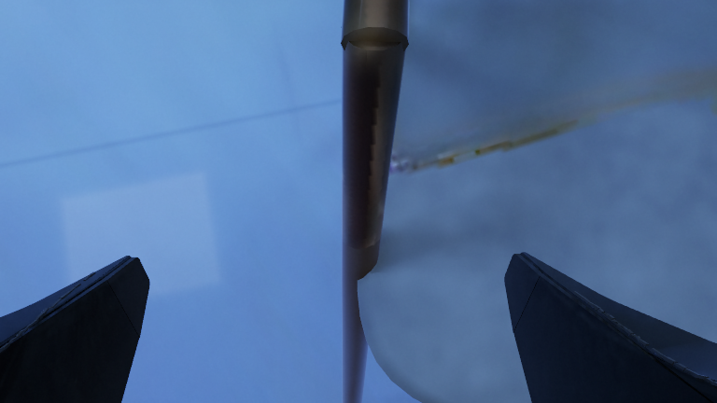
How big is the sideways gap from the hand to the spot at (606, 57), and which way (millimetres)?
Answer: Right: 208 mm.
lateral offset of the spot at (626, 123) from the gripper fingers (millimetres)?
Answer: Right: 218 mm.
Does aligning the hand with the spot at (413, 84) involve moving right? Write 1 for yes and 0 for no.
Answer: 1
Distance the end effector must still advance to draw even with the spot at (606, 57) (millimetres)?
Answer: 315 mm.
